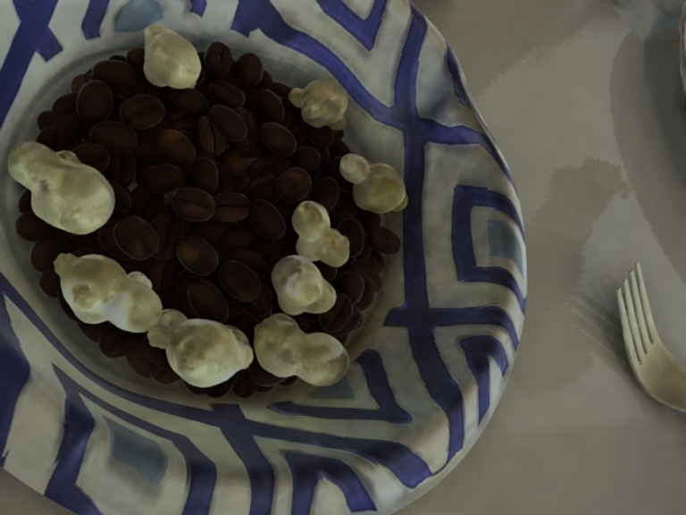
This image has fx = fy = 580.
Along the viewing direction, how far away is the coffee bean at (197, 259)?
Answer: 5 inches
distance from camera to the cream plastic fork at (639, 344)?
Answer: 8 inches
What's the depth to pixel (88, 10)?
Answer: 5 inches
